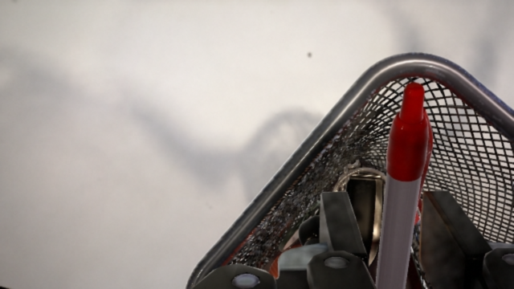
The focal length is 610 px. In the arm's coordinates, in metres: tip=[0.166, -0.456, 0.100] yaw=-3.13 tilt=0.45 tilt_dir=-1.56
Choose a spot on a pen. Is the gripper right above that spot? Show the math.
Pen: pixel (400, 213)
Where the gripper would land: (348, 227)
Gap right in the picture: about 0.007 m
Gap up in the picture: about 0.003 m
Picture right, in the arm's axes = (cos(yaw), sin(yaw)) = (cos(-3.13), sin(-3.13)) = (-1.000, -0.012)
Picture up, in the arm's axes = (-sin(yaw), cos(yaw)) = (0.012, -1.000)
Move = gap right * picture right + gap up * picture up = 0.007 * (-1.000, -0.012) + 0.003 * (0.012, -1.000) = (-0.007, -0.003) m
New position = tip + move = (0.166, -0.456) + (-0.007, -0.003) = (0.159, -0.459) m
Length of the move = sqrt((-0.007)^2 + (-0.003)^2) = 0.008 m
Lined up (within 0.02 m)? 0.008 < 0.02, so yes
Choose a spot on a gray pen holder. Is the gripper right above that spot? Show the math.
Gray pen holder: pixel (319, 165)
Where the gripper would land: (348, 227)
Gap right in the picture: about -0.017 m
Gap up in the picture: about 0.017 m
Picture right, in the arm's axes = (cos(yaw), sin(yaw)) = (cos(-3.13), sin(-3.13)) = (-1.000, -0.012)
Picture up, in the arm's axes = (-sin(yaw), cos(yaw)) = (0.012, -1.000)
Move = gap right * picture right + gap up * picture up = -0.017 * (-1.000, -0.012) + 0.017 * (0.012, -1.000) = (0.017, -0.017) m
New position = tip + move = (0.166, -0.456) + (0.017, -0.017) = (0.183, -0.473) m
Length of the move = sqrt(0.017^2 + (-0.017)^2) = 0.024 m
Lined up (within 0.02 m)? 0.024 >= 0.02, so no
